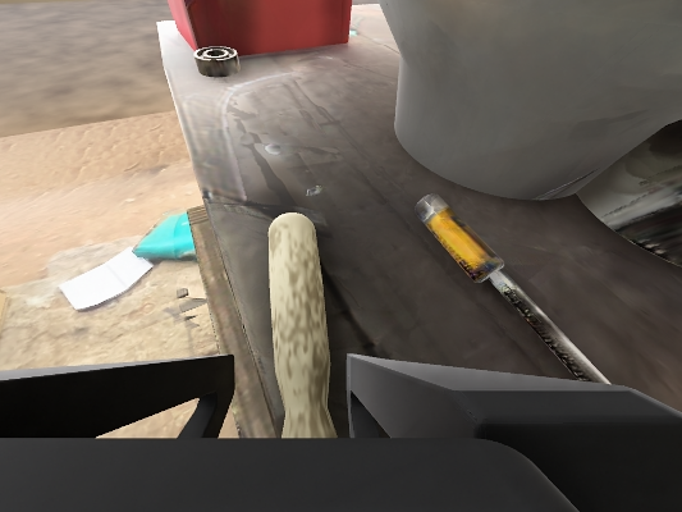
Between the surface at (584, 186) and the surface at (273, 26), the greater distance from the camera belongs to the surface at (273, 26).
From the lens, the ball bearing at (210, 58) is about 24 centimeters away.
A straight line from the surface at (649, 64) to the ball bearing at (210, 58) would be 30 centimeters long.
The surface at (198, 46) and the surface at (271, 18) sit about 9 centimeters from each other.
